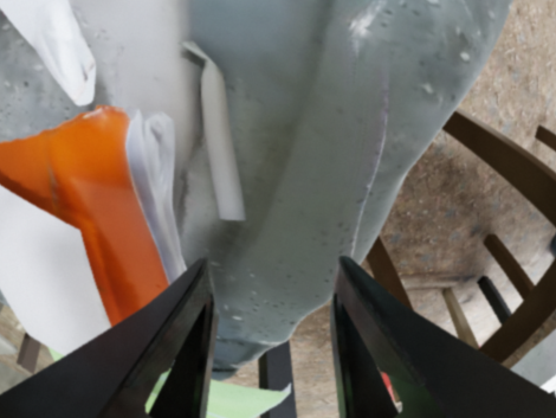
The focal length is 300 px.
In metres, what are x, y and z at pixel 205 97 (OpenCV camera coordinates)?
(-0.046, -0.071, 0.176)

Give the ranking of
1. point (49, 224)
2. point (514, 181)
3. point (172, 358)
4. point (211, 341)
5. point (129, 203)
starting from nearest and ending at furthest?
point (172, 358), point (211, 341), point (49, 224), point (129, 203), point (514, 181)

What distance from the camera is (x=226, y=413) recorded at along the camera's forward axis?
30.3 centimetres

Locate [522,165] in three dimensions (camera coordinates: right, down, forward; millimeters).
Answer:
(289, -47, 264)

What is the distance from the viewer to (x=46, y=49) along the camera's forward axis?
4.14 inches

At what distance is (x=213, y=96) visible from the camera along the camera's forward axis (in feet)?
0.575

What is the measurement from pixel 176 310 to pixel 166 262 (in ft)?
0.439

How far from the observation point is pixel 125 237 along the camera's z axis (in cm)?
16.1

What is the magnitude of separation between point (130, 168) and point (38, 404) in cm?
13.1

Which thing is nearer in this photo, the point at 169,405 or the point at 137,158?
the point at 169,405

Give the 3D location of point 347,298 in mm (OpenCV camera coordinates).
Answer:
(19, 25, 78)

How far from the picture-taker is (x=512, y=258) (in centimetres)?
69.7

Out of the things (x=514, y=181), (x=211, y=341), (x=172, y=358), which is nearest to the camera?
(x=172, y=358)

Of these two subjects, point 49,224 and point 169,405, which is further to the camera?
point 49,224

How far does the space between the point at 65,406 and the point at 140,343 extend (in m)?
0.020

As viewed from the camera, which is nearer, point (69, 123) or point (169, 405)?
point (169, 405)

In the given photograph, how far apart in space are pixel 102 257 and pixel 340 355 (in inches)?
6.38

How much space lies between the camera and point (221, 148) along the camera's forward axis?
19.8 cm

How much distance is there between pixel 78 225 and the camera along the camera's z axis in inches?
6.08

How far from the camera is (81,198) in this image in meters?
0.143

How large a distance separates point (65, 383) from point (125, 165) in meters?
0.124

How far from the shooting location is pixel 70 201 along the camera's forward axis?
14.4cm
